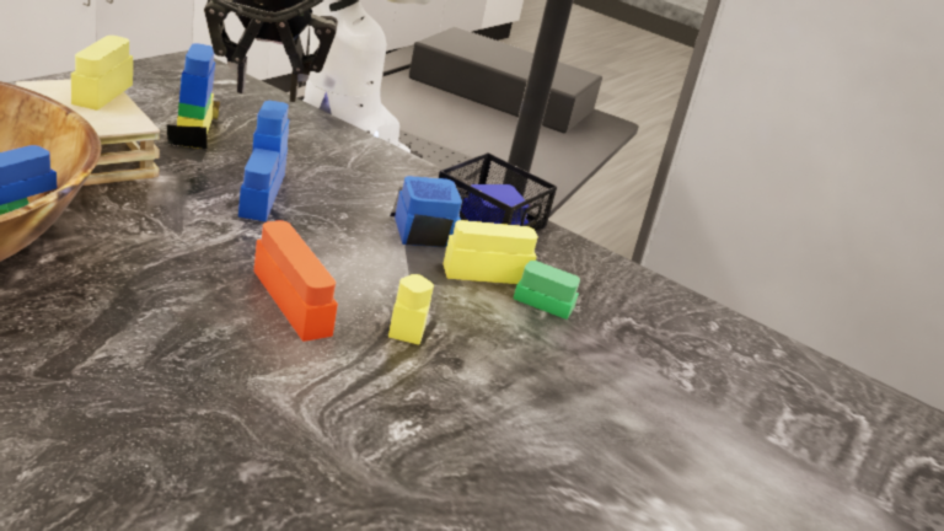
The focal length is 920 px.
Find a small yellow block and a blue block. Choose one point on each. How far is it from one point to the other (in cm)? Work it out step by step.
Small yellow block: pixel (408, 318), depth ≈ 88.3 cm
Blue block: pixel (199, 70), depth ≈ 111.0 cm
Offset in the image plane ≈ 39.3 cm
Depth offset = 111.0 - 88.3 = 22.7 cm
Distance = √(offset in the image plane² + depth offset²) = √(39.3² + 22.7²) = 45.4 cm
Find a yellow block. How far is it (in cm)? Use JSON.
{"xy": [89, 82], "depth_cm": 104.2}
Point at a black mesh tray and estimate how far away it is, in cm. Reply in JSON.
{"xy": [484, 165], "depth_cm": 118.8}
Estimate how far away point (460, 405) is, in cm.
83.0
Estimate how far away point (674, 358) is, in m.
0.966
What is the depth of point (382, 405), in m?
0.808
